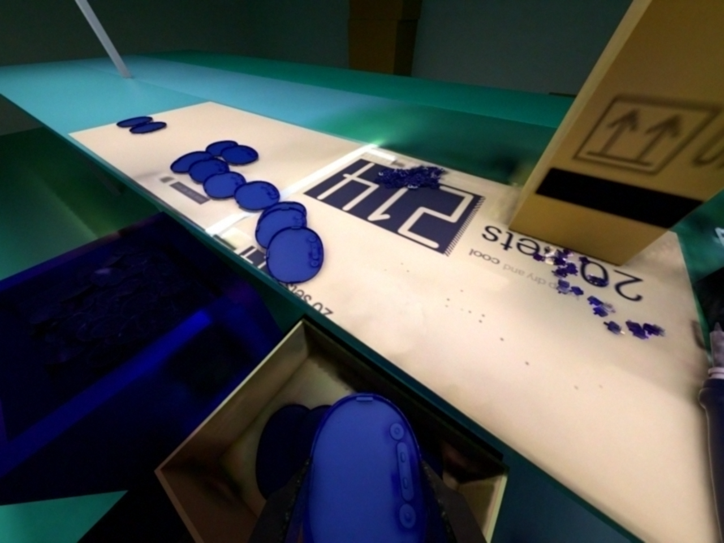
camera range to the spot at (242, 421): 238 mm
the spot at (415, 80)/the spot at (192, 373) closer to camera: the spot at (192, 373)
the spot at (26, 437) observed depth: 407 mm
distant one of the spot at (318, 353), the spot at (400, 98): the spot at (400, 98)
